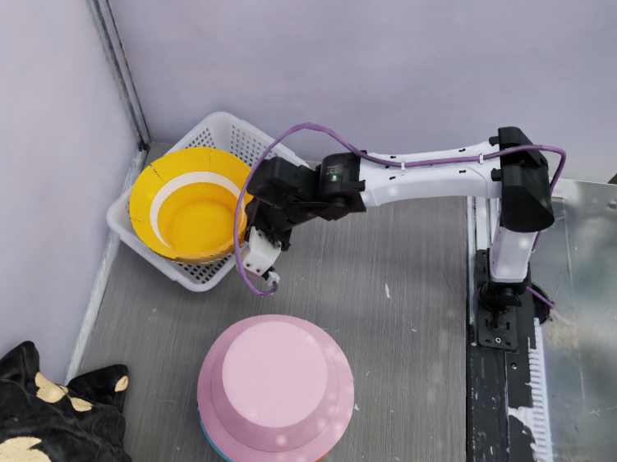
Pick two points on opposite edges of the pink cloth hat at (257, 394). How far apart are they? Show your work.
Real size: about 23.3 cm
Opposite edges: (197, 394), (354, 394)
Size in pixels = 354 - 197 = 157 px
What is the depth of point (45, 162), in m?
0.88
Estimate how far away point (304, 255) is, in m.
1.15
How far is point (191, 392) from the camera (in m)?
1.02
